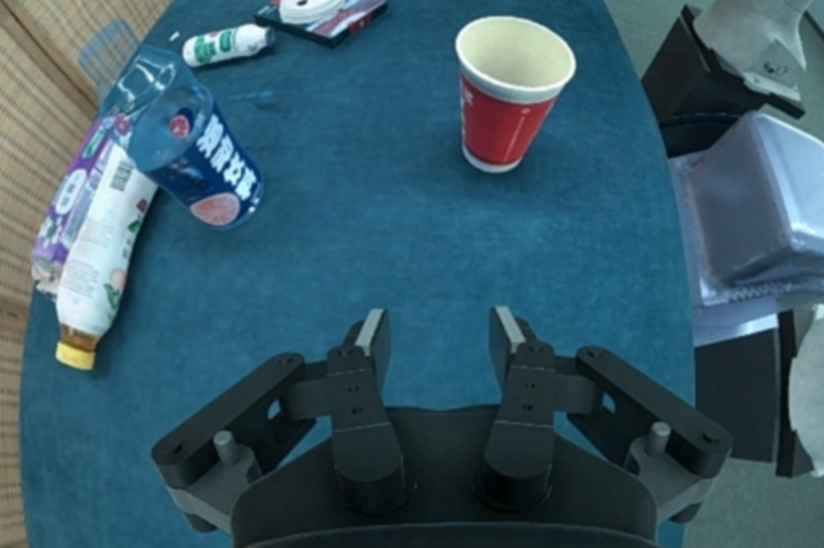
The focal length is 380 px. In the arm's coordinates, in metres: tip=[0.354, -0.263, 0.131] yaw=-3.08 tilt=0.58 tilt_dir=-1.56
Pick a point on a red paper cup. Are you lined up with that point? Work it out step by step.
Red paper cup: at (499, 120)
Going straight down, the gripper lands at: (435, 356)
Offset right in the picture ~ 0.044 m
Offset up in the picture ~ 0.146 m
Picture right, in the arm's axes = (cos(yaw), sin(yaw)) = (cos(-3.08), sin(-3.08)) = (-0.998, -0.062)
Picture up, in the arm's axes = (-sin(yaw), cos(yaw)) = (0.062, -0.998)
Move = offset right * picture right + offset up * picture up = 0.044 * (-0.998, -0.062) + 0.146 * (0.062, -0.998) = (-0.035, -0.148) m
New position = tip + move = (0.354, -0.263) + (-0.035, -0.148) = (0.319, -0.411) m
Distance to move = sqrt((-0.035)**2 + (-0.148)**2) = 0.152 m
Lined up (within 0.02 m)? 0.152 >= 0.02, so no
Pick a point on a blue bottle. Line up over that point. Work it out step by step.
Blue bottle: at (202, 161)
Going straight down, the gripper lands at: (435, 356)
Offset right in the picture ~ -0.150 m
Offset up in the picture ~ 0.111 m
Picture right, in the arm's axes = (cos(yaw), sin(yaw)) = (cos(-3.08), sin(-3.08)) = (-0.998, -0.062)
Picture up, in the arm's axes = (-sin(yaw), cos(yaw)) = (0.062, -0.998)
Move = offset right * picture right + offset up * picture up = -0.150 * (-0.998, -0.062) + 0.111 * (0.062, -0.998) = (0.157, -0.101) m
New position = tip + move = (0.354, -0.263) + (0.157, -0.101) = (0.511, -0.364) m
Distance to move = sqrt(0.157**2 + (-0.101)**2) = 0.187 m
Lined up to begin with (within 0.02 m)? 0.187 >= 0.02, so no
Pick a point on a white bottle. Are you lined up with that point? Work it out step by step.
White bottle: at (120, 197)
Going straight down, the gripper lands at: (435, 356)
Offset right in the picture ~ -0.276 m
Offset up in the picture ~ 0.122 m
Picture right, in the arm's axes = (cos(yaw), sin(yaw)) = (cos(-3.08), sin(-3.08)) = (-0.998, -0.062)
Picture up, in the arm's axes = (-sin(yaw), cos(yaw)) = (0.062, -0.998)
Move = offset right * picture right + offset up * picture up = -0.276 * (-0.998, -0.062) + 0.122 * (0.062, -0.998) = (0.283, -0.105) m
New position = tip + move = (0.354, -0.263) + (0.283, -0.105) = (0.637, -0.368) m
Distance to move = sqrt(0.283**2 + (-0.105)**2) = 0.302 m
Lined up (within 0.02 m)? 0.302 >= 0.02, so no
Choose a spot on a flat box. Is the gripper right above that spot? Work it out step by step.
Flat box: at (362, 6)
Going straight down, the gripper lands at: (435, 356)
Offset right in the picture ~ -0.078 m
Offset up in the picture ~ 0.390 m
Picture right, in the arm's axes = (cos(yaw), sin(yaw)) = (cos(-3.08), sin(-3.08)) = (-0.998, -0.062)
Picture up, in the arm's axes = (-sin(yaw), cos(yaw)) = (0.062, -0.998)
Move = offset right * picture right + offset up * picture up = -0.078 * (-0.998, -0.062) + 0.390 * (0.062, -0.998) = (0.102, -0.384) m
New position = tip + move = (0.354, -0.263) + (0.102, -0.384) = (0.456, -0.647) m
Distance to move = sqrt(0.102**2 + (-0.384)**2) = 0.397 m
Lined up (within 0.02 m)? 0.397 >= 0.02, so no
